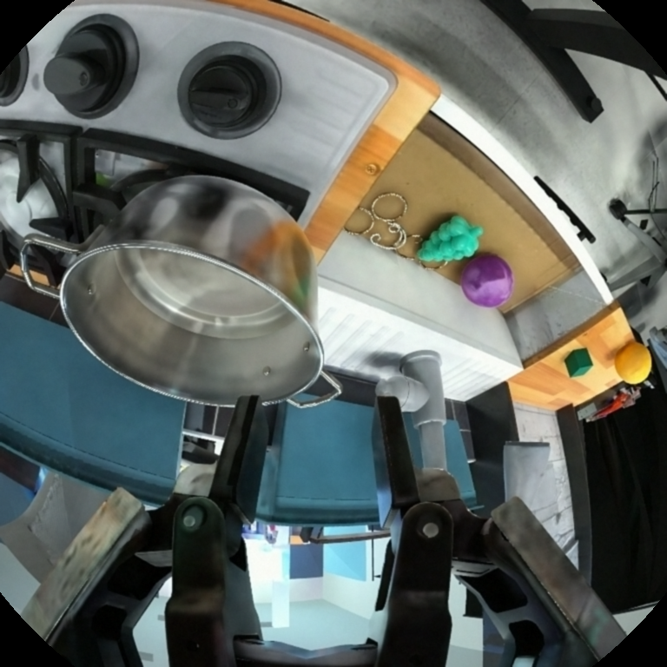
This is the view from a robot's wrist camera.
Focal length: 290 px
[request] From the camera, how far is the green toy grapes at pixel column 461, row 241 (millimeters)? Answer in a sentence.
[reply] The estimated depth of the green toy grapes at pixel column 461, row 241 from the camera is 244 mm.
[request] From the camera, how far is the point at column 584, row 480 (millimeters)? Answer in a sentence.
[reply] The estimated depth of the point at column 584, row 480 from the camera is 405 mm.
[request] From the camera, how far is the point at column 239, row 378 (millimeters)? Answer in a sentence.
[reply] The estimated depth of the point at column 239, row 378 from the camera is 181 mm.
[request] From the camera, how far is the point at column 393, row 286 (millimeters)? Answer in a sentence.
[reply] The estimated depth of the point at column 393, row 286 from the camera is 277 mm.
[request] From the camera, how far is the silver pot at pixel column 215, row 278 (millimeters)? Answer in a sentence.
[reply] The estimated depth of the silver pot at pixel column 215, row 278 from the camera is 164 mm.
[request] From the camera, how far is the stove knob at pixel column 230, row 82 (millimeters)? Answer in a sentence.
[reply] The estimated depth of the stove knob at pixel column 230, row 82 from the camera is 79 mm.
